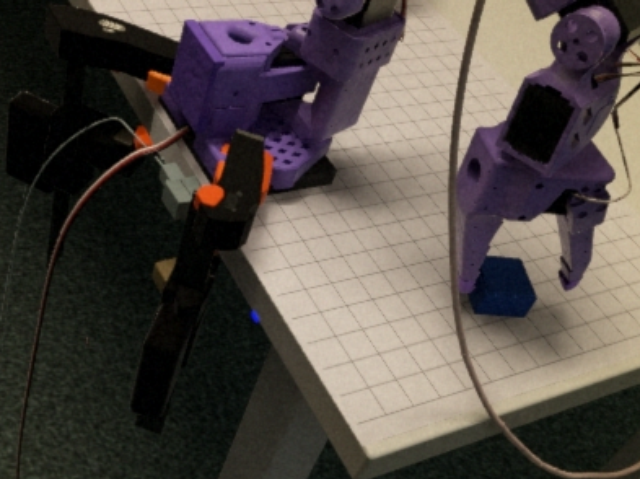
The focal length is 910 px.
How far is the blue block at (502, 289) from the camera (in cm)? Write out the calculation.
True size ≈ 3.4 cm
Edge pixels: (500, 315), (505, 257)
Apparent size = √((505 − 500)² + (315 − 257)²) = 58 px
Depth = focal length × true size ÷ apparent size = 910 × 3.4 ÷ 58 = 53.3 cm
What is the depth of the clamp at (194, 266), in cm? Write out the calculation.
True size ≈ 18.1 cm
Edge pixels: (130, 410), (253, 135)
Apparent size = √((253 − 130)² + (410 − 135)²) = 301 px
Depth = focal length × true size ÷ apparent size = 910 × 18.1 ÷ 301 = 54.7 cm
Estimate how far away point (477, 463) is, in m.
1.37
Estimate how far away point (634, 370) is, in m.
0.52
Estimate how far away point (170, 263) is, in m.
0.56
